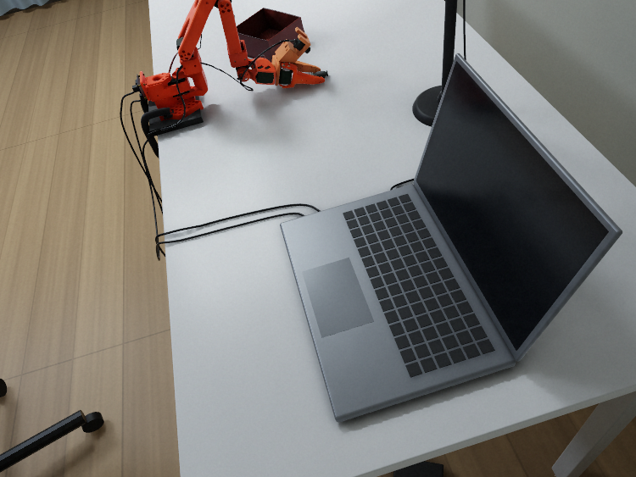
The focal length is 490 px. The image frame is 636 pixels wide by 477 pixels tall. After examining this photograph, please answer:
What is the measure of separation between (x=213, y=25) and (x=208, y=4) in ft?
1.374

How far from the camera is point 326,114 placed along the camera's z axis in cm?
94.2

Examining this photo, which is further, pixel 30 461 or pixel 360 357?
pixel 30 461

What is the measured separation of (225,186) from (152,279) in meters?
0.987

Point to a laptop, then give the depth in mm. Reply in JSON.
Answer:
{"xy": [522, 254], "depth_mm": 536}

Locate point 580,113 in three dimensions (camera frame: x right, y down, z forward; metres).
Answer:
(0.697, -0.333, 1.307)

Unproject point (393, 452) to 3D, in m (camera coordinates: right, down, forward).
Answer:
(0.083, 0.233, 0.537)

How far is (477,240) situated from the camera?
0.618 m

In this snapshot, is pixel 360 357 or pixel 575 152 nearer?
pixel 360 357

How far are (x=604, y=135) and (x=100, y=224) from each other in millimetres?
1734

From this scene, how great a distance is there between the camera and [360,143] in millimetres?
873

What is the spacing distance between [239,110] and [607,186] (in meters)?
0.669

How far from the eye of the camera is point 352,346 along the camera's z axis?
24.05 inches

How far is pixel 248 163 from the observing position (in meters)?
0.886

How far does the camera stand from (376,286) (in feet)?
2.166

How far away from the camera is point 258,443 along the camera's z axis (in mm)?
566

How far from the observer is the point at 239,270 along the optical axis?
73.2cm

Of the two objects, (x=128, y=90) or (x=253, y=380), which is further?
(x=128, y=90)
